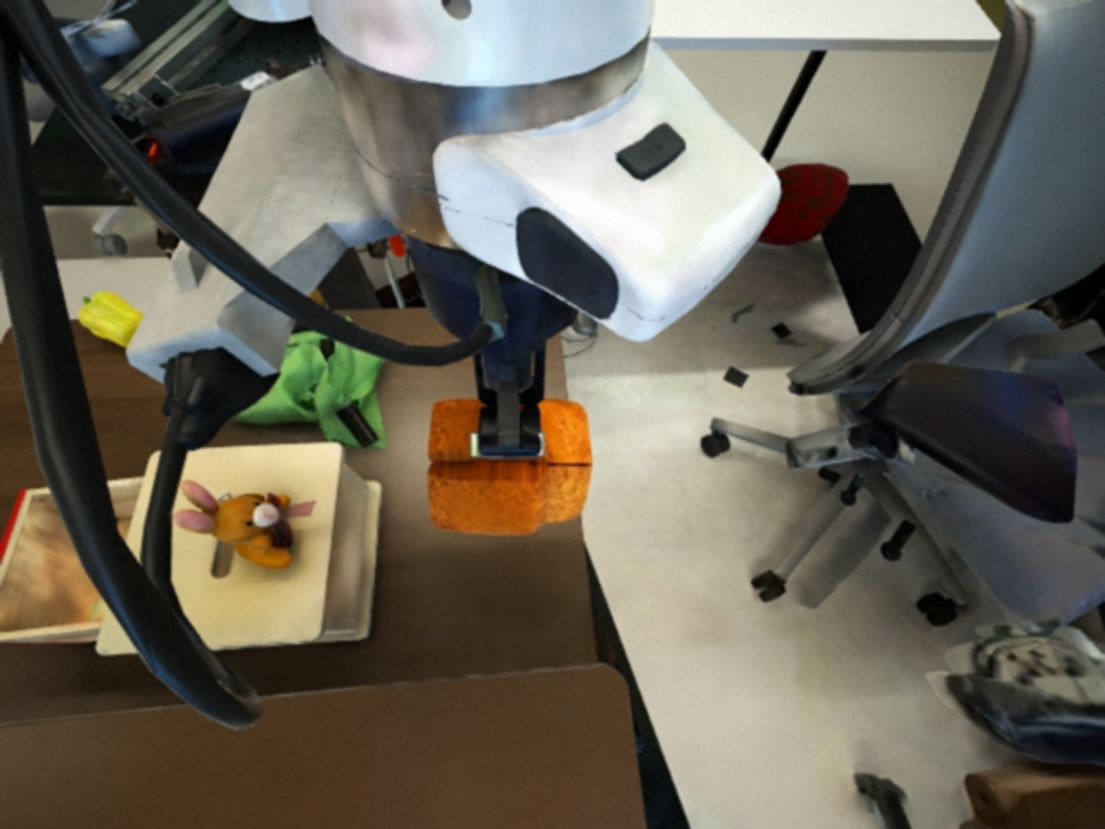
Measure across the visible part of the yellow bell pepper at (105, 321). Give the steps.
Actual size ≈ 5.2 cm
Edge pixels: (98, 336), (118, 295)
Size in pixels = √((118 - 98)² + (336 - 295)²) = 46 px
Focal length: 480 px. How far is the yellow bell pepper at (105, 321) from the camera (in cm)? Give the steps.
Depth = focal length · actual size / size in pixels = 480 · 5.2 / 46 = 54.3 cm
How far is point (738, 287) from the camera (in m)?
1.518
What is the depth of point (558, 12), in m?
0.098
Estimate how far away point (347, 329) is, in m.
0.100
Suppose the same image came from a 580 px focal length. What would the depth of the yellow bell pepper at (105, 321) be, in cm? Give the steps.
Depth = focal length · actual size / size in pixels = 580 · 5.2 / 46 = 65.6 cm
